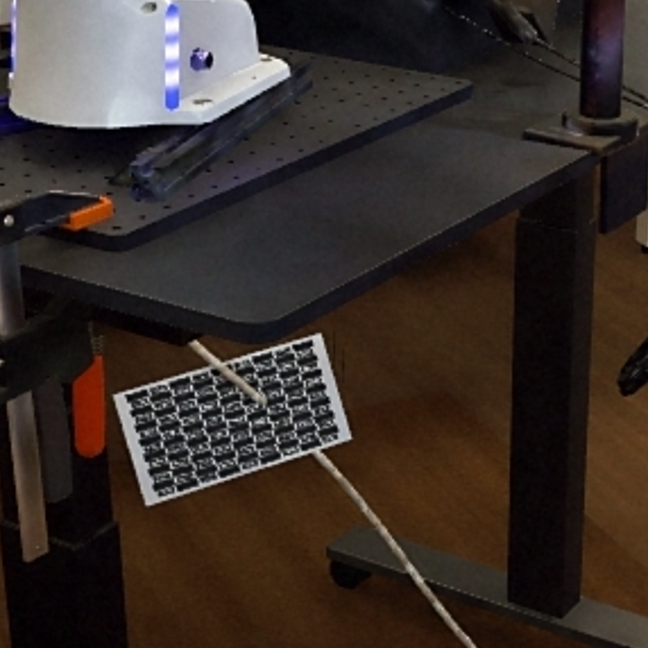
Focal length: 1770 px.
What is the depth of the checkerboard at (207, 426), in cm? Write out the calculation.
Actual size ≈ 22.6 cm
Endpoints: (129, 450), (337, 388)
Size in the image = √((337 - 129)² + (450 - 388)²) = 217 px
Depth = focal length × actual size / size in the image = 1770 × 22.6 / 217 = 184.3 cm
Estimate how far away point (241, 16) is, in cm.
136.5
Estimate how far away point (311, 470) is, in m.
2.610
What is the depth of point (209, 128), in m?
1.302
